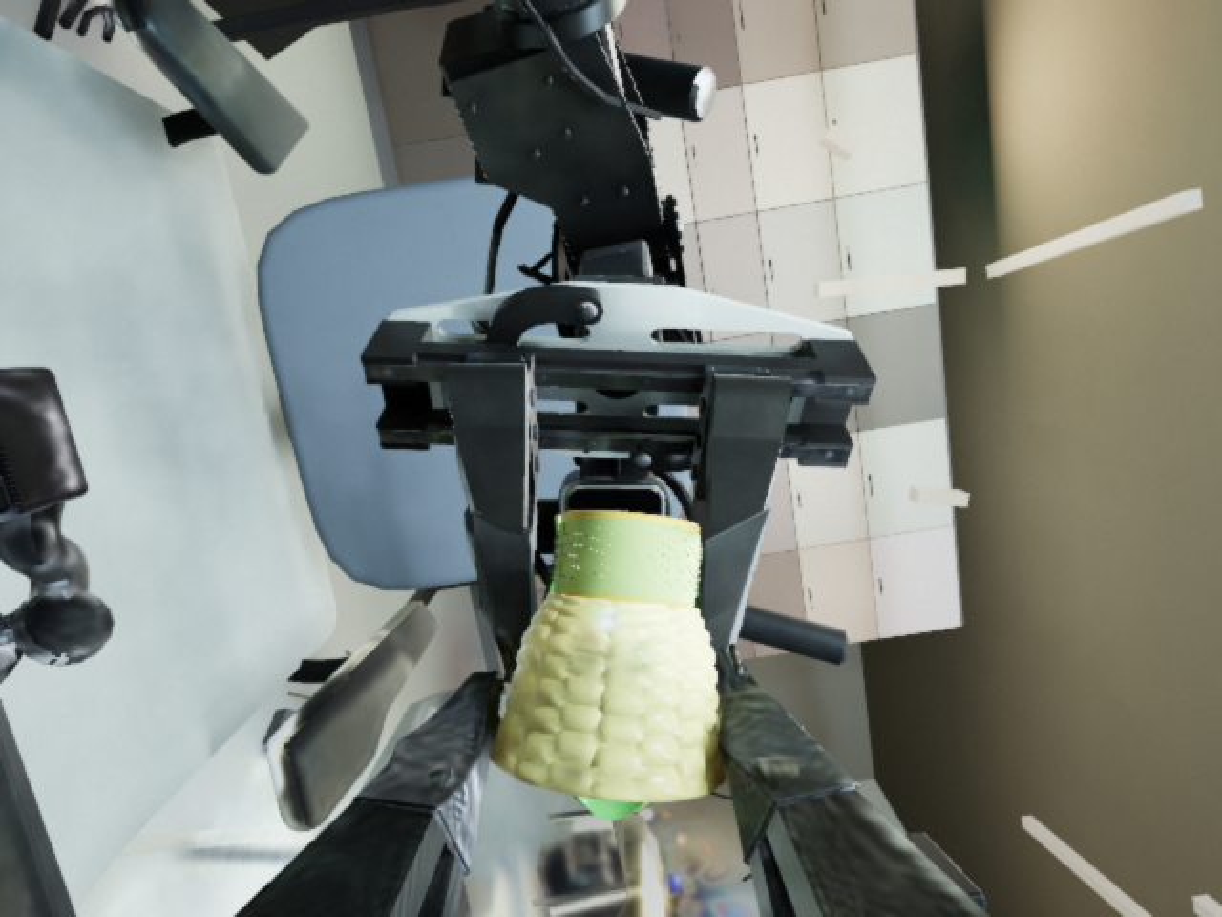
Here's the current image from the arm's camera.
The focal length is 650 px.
Could a parallel gripper set to 2 centimeters close around the yellow corn at pixel (602, 684)?
no
